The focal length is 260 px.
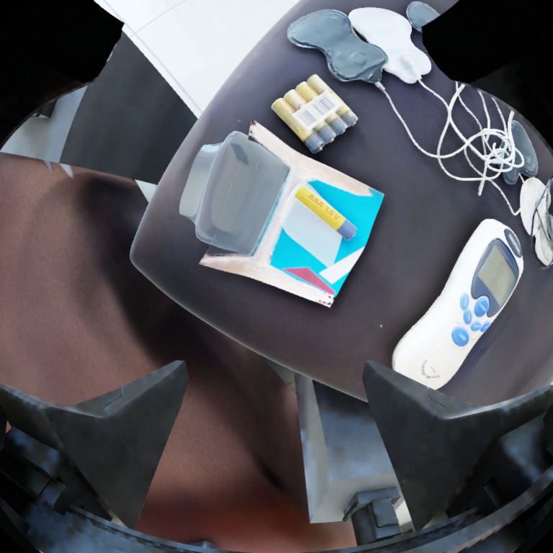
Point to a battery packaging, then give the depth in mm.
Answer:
(299,225), 156 mm

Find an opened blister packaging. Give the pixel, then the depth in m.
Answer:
(240,169), 0.122 m

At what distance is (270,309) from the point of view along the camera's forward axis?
0.177 meters

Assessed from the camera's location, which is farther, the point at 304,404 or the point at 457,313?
the point at 304,404

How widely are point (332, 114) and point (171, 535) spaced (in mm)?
642

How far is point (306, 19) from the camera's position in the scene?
123 mm

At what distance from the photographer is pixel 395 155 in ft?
0.500

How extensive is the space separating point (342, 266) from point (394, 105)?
127 mm

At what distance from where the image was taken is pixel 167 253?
0.170 meters

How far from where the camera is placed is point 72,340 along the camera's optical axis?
0.253 m

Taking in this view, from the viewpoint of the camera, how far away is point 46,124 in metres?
0.141

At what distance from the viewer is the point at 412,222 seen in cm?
16.3

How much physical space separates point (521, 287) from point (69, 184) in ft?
1.946

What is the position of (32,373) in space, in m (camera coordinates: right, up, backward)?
(-0.381, -0.151, -0.251)

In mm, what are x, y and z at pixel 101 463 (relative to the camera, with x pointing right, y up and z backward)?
(-47, -50, -44)

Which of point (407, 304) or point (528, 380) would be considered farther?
point (528, 380)

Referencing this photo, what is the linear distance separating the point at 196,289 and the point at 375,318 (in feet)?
0.436

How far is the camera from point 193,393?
313mm
